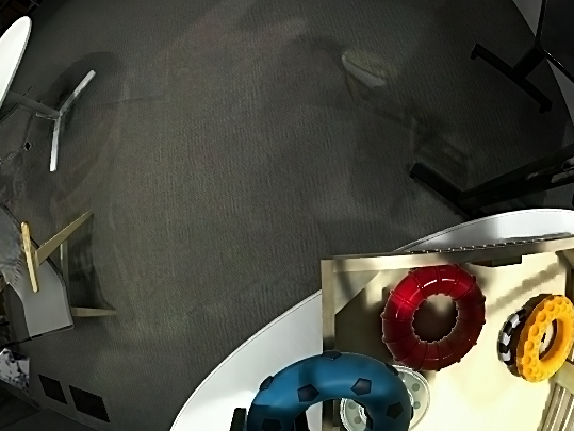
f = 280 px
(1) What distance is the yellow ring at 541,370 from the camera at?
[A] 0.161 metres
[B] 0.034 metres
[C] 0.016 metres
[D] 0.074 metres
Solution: [A] 0.161 metres
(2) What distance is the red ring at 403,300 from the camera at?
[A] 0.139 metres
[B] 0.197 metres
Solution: [B] 0.197 metres
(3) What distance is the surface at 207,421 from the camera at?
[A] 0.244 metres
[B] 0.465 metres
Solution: [A] 0.244 metres
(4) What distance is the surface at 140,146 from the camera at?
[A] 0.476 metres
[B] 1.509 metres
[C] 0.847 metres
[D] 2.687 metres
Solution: [B] 1.509 metres
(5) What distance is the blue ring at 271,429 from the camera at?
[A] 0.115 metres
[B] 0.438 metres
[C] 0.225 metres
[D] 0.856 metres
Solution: [A] 0.115 metres
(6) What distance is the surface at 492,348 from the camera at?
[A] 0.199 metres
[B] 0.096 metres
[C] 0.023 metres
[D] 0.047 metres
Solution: [A] 0.199 metres
